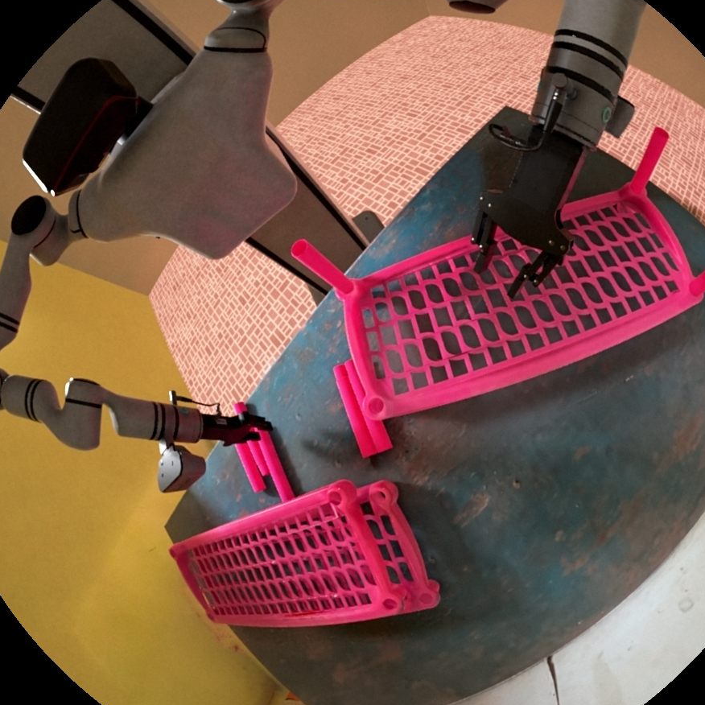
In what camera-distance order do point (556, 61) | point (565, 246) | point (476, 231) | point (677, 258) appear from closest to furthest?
1. point (556, 61)
2. point (565, 246)
3. point (476, 231)
4. point (677, 258)

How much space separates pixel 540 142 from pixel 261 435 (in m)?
0.62

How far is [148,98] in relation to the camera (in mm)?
287

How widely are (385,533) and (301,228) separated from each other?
0.70 metres

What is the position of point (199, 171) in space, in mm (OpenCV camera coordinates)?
(-200, -231, 313)

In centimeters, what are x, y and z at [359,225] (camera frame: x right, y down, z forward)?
(2.3, -51.0, 116.1)

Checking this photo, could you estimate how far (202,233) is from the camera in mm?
404

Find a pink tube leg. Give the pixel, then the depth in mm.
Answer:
(344, 384), 532 mm

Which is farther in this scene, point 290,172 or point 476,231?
point 290,172

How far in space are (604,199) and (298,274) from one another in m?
0.79

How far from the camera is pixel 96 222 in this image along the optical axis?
0.981 ft

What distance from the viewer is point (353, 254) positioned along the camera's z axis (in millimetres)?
901

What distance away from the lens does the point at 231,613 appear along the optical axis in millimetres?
535

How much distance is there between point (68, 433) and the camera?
9.94 inches

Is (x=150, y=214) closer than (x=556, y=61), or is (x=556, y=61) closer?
(x=556, y=61)

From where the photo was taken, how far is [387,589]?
1.218ft

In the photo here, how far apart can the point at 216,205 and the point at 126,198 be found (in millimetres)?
133

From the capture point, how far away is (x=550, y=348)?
356 mm

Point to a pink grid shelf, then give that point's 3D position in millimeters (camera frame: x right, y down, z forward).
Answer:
(528, 365), at (240, 18, 371)
